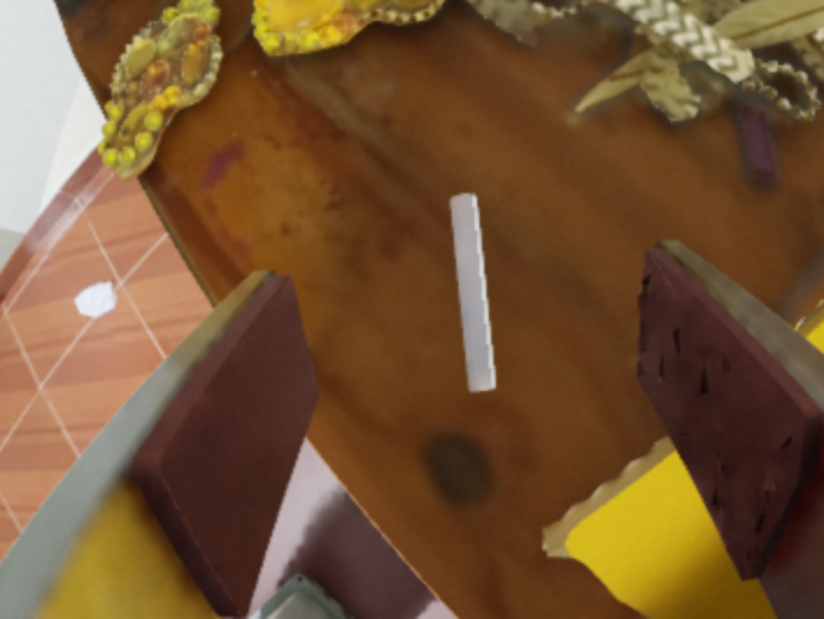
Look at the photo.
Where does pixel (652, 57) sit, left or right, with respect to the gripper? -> Right.
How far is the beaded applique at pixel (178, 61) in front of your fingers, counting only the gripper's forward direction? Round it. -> 4 in.
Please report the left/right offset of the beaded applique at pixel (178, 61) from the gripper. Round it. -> Left: 4 in.
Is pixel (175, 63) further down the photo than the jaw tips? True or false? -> False.
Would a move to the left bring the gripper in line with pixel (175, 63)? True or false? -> True.
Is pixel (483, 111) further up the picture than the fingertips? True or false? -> True.
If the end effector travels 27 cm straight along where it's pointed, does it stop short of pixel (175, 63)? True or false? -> False.
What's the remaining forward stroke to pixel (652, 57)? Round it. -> 4 in.
